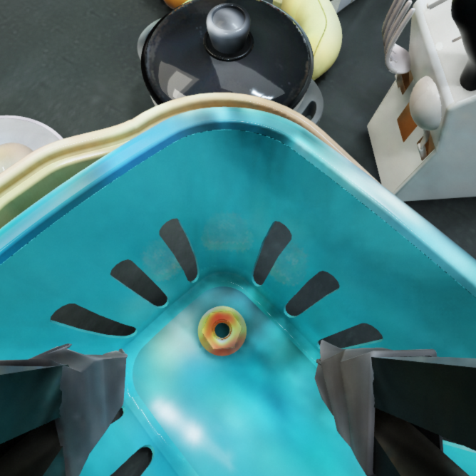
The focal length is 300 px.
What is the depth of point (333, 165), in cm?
10.3
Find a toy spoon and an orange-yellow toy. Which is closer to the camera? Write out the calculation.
Toy spoon: at (429, 115), depth: about 15.0 cm
Orange-yellow toy: at (209, 323), depth: about 20.0 cm
Compare the depths: 15.0 < 20.0
Closer: toy spoon
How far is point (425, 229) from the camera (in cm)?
9.7
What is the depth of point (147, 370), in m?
0.204
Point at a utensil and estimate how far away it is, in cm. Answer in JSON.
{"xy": [397, 55], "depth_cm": 18.3}
